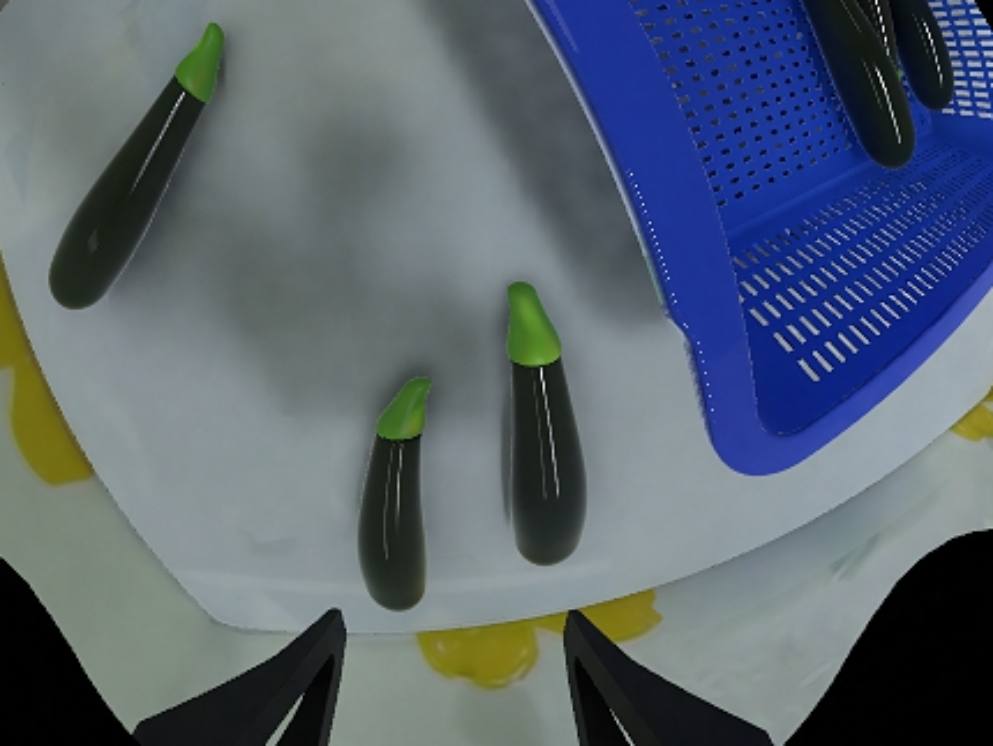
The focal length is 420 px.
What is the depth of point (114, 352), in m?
0.212
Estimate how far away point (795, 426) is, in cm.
10.4
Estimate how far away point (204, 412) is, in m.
0.226
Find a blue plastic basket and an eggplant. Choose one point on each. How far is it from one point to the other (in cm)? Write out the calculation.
Blue plastic basket: at (620, 93), depth ≈ 7.1 cm
Eggplant: at (391, 571), depth ≈ 21.4 cm
Difference in the image plane ≈ 20.0 cm
Depth difference = 21.4 − 7.1 = 14.3 cm
Total distance = √(difference in the image plane² + depth difference²) = √(20.0² + 14.3²) = 24.6 cm
